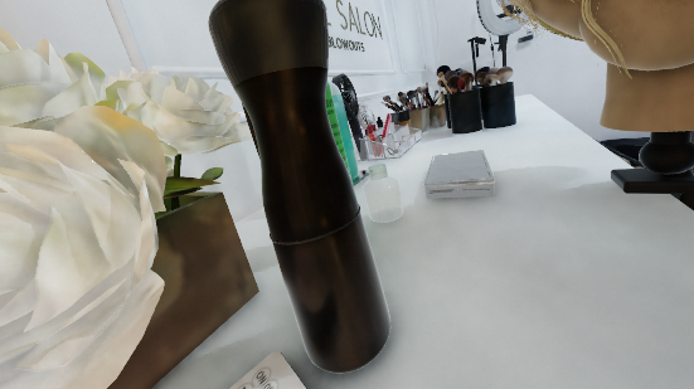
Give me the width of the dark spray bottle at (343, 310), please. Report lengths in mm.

Roughly 45 mm.

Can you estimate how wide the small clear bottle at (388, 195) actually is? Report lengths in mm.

About 38 mm across.

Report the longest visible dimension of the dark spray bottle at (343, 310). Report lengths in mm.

around 146 mm

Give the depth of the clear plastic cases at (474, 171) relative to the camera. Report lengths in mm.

Estimated at 300 mm.

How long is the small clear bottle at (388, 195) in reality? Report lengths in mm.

Estimated 64 mm.

